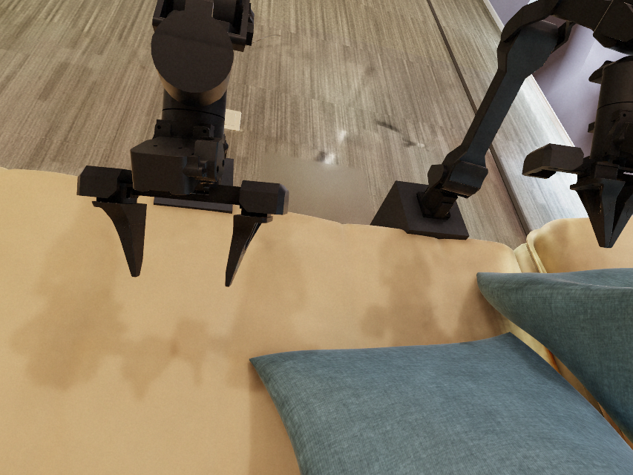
depth reading for the surface at [153, 401] ... 589 millimetres
the surface at [40, 416] camera range ... 539 millimetres
measured distance the surface at [152, 307] to the surface at [153, 401] ... 140 millimetres
distance the surface at [92, 360] to the surface at [66, 145] ... 1000 millimetres
the surface at [40, 416]–the surface at [571, 318] distance ... 677 millimetres
closer to viewer the surface at [571, 318] vs the surface at [66, 145] ... The surface at [571, 318]
camera depth of the surface at [92, 360] ... 599 millimetres
the surface at [412, 218] or the surface at [152, 307] farther away ... The surface at [412, 218]
